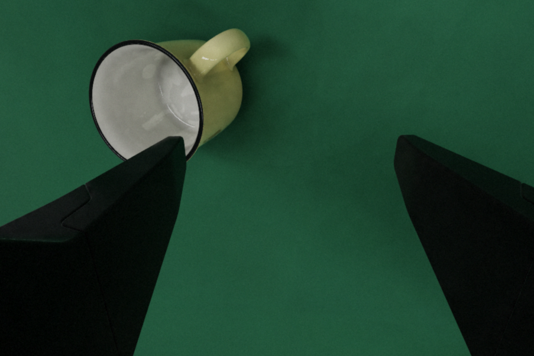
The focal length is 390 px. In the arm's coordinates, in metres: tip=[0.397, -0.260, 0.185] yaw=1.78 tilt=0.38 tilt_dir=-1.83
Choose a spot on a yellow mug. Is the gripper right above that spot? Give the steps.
Yellow mug: pixel (148, 107)
Going straight down, the gripper lands at: (363, 62)
Offset right in the picture ≈ -0.177 m
Offset up in the picture ≈ -0.041 m
Picture right, in the arm's axes = (cos(yaw), sin(yaw)) = (cos(1.78), sin(1.78)) = (-0.208, 0.978)
Picture up, in the arm's axes = (-sin(yaw), cos(yaw)) = (-0.978, -0.208)
Move = offset right × picture right + offset up × picture up = -0.177 × (-0.208, 0.978) + (-0.041) × (-0.978, -0.208) = (0.077, -0.165) m
New position = tip + move = (0.397, -0.260) + (0.077, -0.165) = (0.474, -0.425) m
Distance to move = √(0.077² + (-0.165)²) = 0.182 m
Lined up (within 0.02 m)? 0.182 ≥ 0.02, so no
